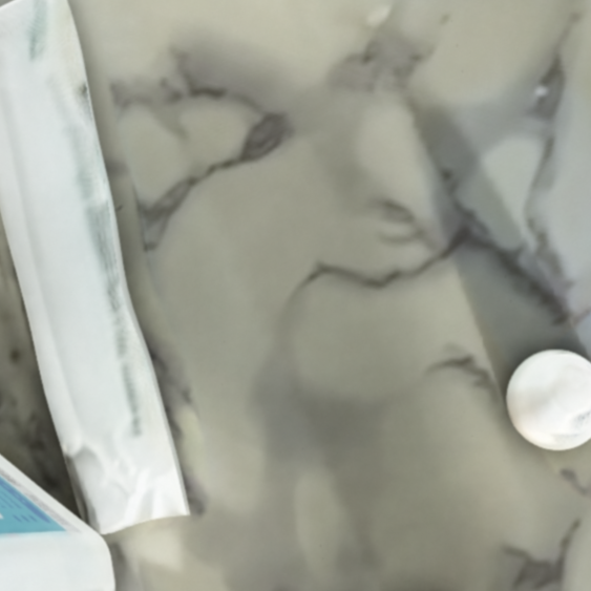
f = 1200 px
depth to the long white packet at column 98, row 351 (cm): 30.9
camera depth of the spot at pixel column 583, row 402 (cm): 28.1
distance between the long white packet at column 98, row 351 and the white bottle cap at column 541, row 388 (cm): 11.2
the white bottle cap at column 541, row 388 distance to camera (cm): 28.7
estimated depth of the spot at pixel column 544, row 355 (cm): 30.4
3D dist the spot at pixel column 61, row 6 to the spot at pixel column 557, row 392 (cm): 16.8
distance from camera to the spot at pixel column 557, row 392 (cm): 28.2
